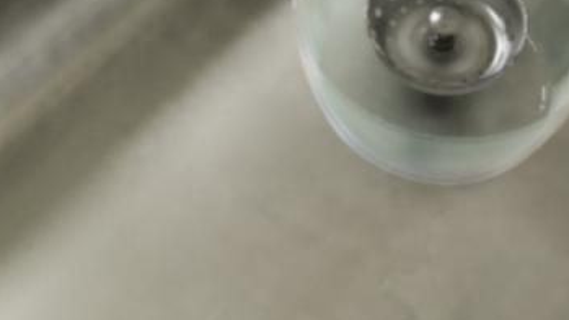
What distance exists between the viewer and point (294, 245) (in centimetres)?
43.4

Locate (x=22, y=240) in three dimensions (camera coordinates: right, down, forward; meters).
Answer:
(-0.123, 0.038, 0.437)

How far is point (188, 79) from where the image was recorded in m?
0.477

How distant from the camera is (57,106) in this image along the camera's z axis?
0.471 meters

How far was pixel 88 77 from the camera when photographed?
0.478 m

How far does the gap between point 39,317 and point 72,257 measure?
0.101ft

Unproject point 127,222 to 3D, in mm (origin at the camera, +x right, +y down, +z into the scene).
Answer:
(-75, 30, 440)

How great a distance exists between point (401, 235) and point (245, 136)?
9.5 centimetres

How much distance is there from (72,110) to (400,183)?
172 millimetres

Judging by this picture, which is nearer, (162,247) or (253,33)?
(162,247)

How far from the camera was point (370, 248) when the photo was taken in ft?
1.419

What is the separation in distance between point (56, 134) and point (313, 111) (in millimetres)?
130

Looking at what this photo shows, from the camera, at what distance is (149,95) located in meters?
0.473

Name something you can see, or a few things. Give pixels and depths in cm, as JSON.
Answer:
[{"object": "steel strainer", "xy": [418, 35], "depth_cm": 44.9}]

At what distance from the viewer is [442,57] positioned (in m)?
0.442

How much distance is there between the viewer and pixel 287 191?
1.464ft

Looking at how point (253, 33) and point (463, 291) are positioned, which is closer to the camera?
point (463, 291)
